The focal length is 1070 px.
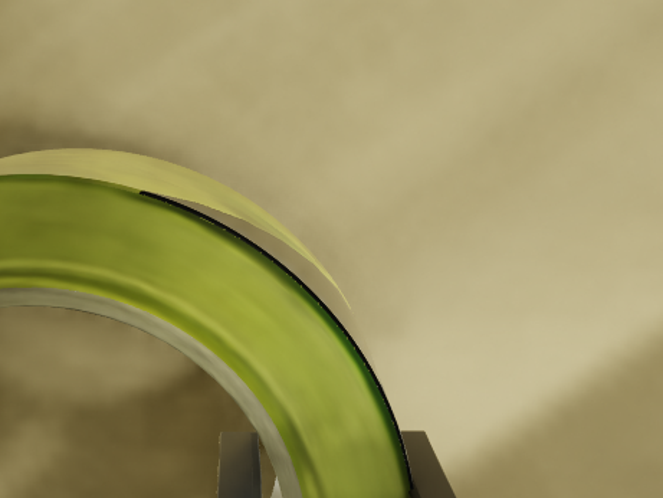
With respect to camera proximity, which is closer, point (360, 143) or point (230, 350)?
point (230, 350)

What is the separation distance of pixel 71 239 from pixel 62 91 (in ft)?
0.25

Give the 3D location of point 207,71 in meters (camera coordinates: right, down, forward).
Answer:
(-0.025, -0.036, 0.219)

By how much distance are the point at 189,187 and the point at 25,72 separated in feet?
0.21

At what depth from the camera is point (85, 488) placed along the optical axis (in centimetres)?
23.0

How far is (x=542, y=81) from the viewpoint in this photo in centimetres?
22.4

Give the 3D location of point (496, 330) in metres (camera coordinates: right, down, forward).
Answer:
(0.035, 0.017, 0.231)

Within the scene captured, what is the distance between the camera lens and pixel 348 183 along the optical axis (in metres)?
0.22

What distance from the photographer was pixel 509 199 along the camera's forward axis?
22.7cm

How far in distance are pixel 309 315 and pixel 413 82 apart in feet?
0.27

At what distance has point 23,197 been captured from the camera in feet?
0.49

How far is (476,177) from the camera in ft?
0.74

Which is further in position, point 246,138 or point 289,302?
point 246,138

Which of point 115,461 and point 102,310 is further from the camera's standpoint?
point 115,461

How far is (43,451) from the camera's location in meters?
0.23

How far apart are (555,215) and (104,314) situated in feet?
0.36

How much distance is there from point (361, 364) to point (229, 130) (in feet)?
0.26

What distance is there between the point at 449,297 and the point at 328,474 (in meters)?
0.08

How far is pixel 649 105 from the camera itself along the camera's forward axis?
226mm

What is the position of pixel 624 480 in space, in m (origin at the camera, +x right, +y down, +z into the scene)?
(0.064, 0.050, 0.239)

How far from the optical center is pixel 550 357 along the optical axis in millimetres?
233
